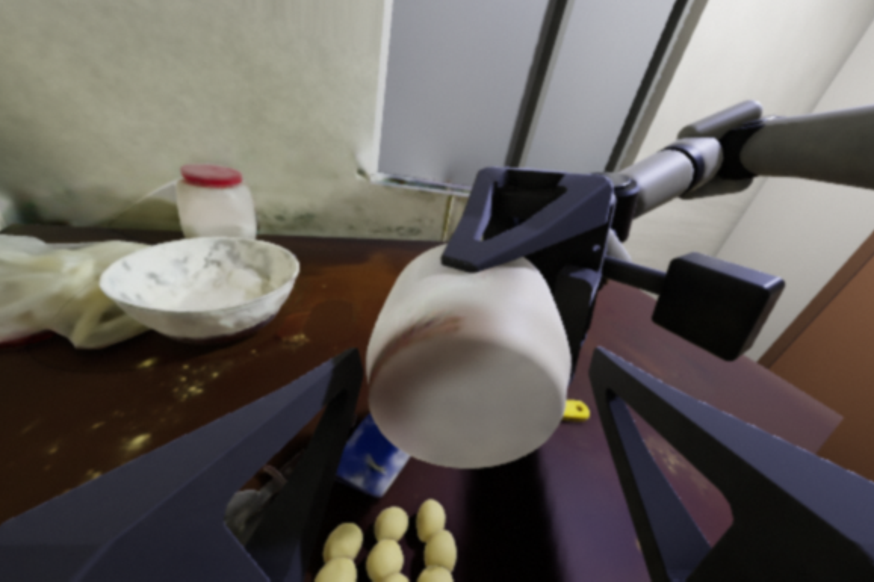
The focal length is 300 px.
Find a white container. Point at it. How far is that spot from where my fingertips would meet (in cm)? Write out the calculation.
Where the fingertips would meet: pixel (476, 361), depth ≈ 11.5 cm
White container: pixel (504, 398), depth ≈ 9.0 cm
Ahead = object depth - fingertip depth = 9.0 - 11.5 = -2.5 cm
Right of the fingertips ≈ 0.8 cm
Down from the fingertips ≈ 0.5 cm
Distance = √(ahead² + right² + down²) = √((-2.5)² + 0.8² + 0.5²) = 2.7 cm
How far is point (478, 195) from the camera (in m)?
0.137
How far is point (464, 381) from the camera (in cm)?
8.6
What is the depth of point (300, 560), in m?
0.078
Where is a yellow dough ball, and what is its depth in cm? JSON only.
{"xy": [351, 532], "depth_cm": 26.8}
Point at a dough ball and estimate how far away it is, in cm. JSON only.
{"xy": [395, 517], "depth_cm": 28.6}
